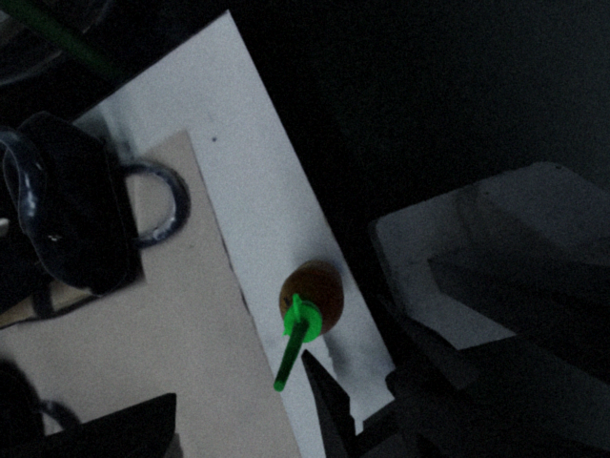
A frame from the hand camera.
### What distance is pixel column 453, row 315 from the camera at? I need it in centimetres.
69.7 cm

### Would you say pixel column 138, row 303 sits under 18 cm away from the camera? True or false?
false

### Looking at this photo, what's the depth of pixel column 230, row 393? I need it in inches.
10.9 in

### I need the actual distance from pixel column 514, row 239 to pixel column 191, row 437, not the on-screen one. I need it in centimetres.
78.6 cm

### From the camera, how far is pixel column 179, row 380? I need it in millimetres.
287 mm

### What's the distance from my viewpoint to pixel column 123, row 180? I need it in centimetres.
30.6 cm

